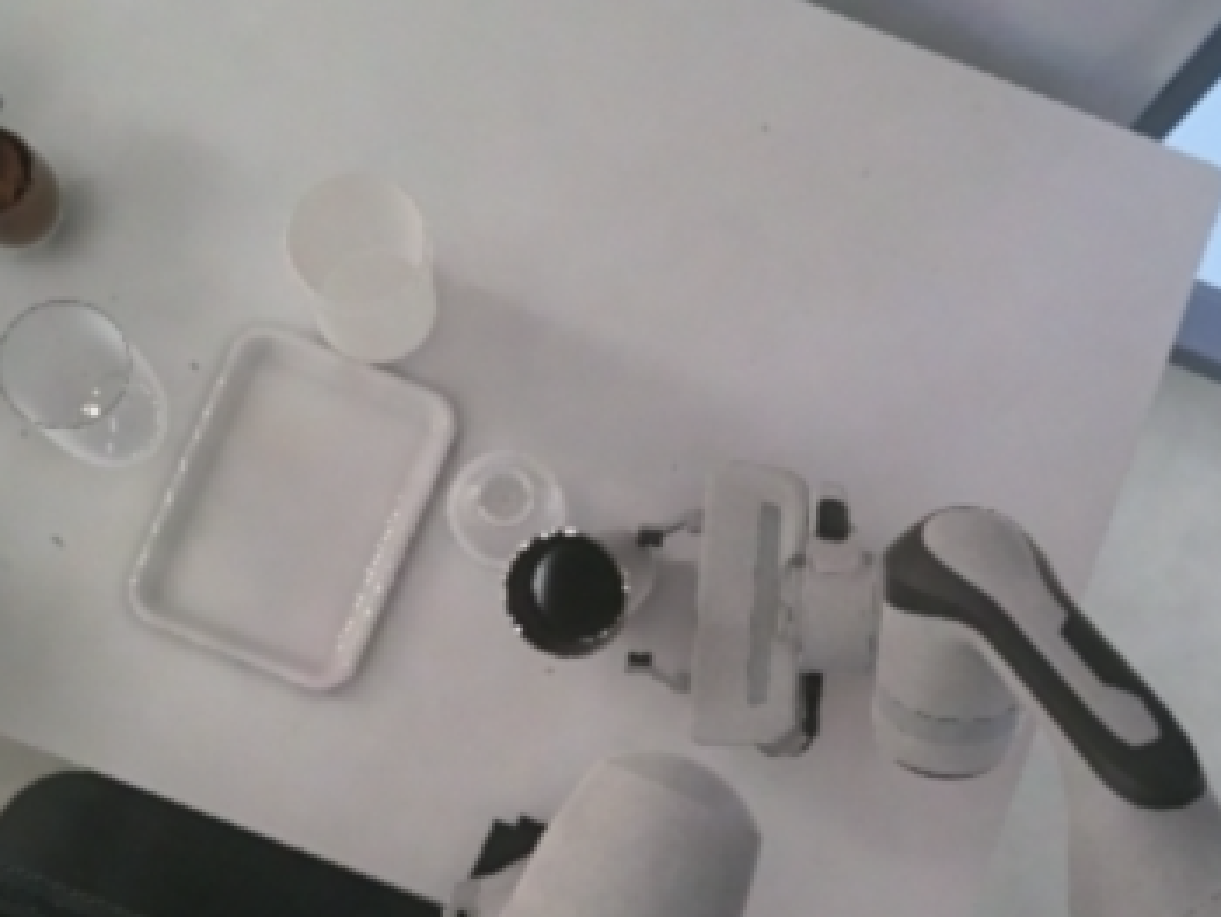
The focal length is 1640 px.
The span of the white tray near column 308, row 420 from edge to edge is 0.18 metres.
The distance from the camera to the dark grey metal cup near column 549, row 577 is 1.13 metres.
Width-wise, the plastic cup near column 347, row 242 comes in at 0.10 metres.
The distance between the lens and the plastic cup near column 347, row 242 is 1.21 metres.
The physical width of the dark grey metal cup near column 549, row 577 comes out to 0.10 metres.
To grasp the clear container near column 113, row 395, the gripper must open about 0.09 metres.
